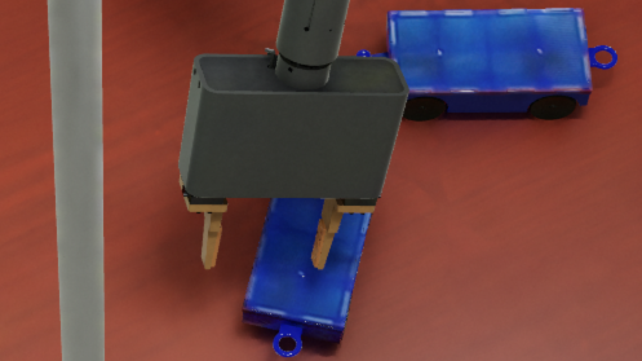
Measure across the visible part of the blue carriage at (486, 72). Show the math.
Real size ≈ 8.0 cm
Endpoints: (486, 9), (487, 112)
Size in pixels = sqrt((487 - 486)^2 + (112 - 9)^2) = 103 px
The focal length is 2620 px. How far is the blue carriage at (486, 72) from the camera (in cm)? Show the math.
Depth = focal length * real size / size in pixels = 2620 * 8.0 / 103 = 203.5 cm
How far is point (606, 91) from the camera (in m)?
2.014
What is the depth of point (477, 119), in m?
2.007
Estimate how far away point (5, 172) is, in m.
2.005
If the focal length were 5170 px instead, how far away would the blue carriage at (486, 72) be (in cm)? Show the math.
Depth = focal length * real size / size in pixels = 5170 * 8.0 / 103 = 401.6 cm
